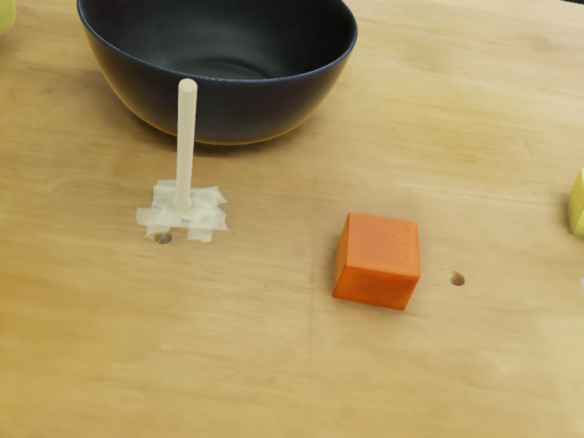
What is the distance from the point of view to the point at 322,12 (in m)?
0.368

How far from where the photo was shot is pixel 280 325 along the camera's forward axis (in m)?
0.245

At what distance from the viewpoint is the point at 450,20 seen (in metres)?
0.521

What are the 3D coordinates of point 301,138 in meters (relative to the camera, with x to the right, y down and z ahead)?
(0.006, -0.054, 0.349)

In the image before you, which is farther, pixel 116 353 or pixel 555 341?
pixel 555 341

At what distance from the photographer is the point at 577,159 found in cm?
38.2

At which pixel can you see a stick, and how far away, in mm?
(183, 119), 217 mm

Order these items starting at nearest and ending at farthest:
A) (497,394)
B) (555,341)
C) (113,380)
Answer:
(113,380)
(497,394)
(555,341)

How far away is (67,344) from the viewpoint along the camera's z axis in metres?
0.223

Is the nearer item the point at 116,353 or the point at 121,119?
the point at 116,353

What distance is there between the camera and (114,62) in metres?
0.275

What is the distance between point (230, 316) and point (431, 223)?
0.137m

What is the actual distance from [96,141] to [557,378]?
0.282m

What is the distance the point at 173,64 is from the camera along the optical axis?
0.380 meters

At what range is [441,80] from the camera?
433 millimetres

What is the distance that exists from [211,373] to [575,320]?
0.192 metres

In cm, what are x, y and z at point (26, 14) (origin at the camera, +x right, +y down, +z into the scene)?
(-20.7, -16.0, 40.6)

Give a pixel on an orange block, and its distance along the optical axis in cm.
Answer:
(371, 272), 24.3 cm

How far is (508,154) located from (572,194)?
2.19 inches
